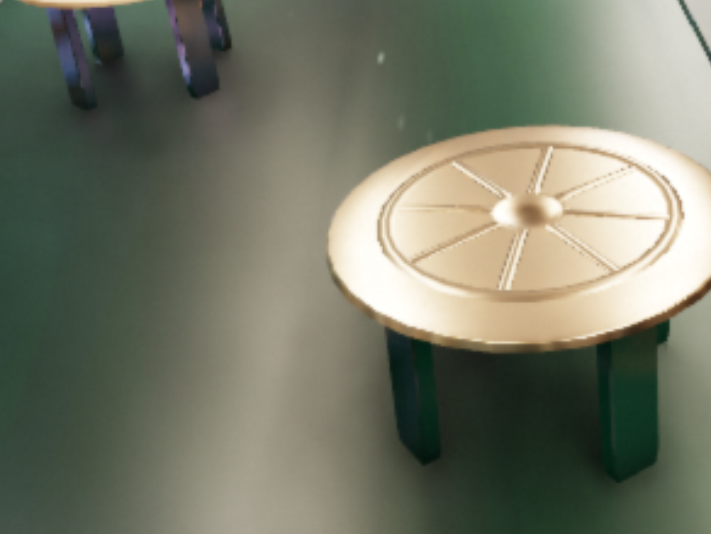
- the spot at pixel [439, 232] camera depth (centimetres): 28.3
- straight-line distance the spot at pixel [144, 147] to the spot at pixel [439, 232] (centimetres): 24.1
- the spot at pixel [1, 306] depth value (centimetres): 39.9
